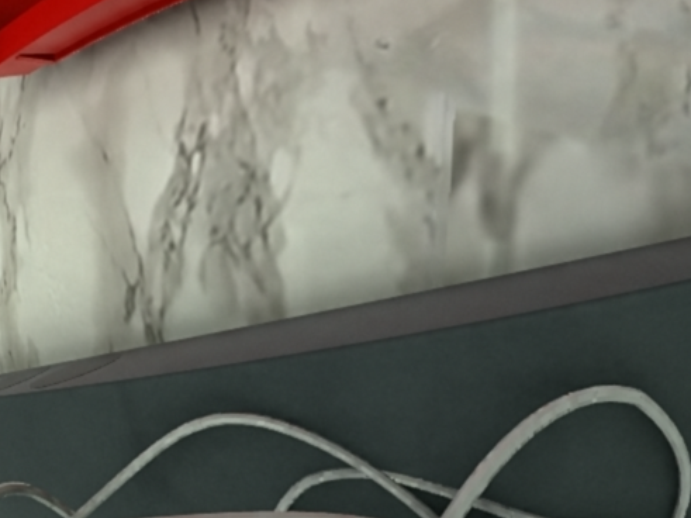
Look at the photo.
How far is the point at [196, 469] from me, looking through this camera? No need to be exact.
In this image, the depth of the point at [196, 469] is roughly 11 centimetres.
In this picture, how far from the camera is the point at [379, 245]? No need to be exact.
The range from the camera to the point at [379, 245] is 13 centimetres.
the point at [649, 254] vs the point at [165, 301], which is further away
Seen from the camera, of the point at [649, 254] and the point at [165, 301] the further one is the point at [165, 301].
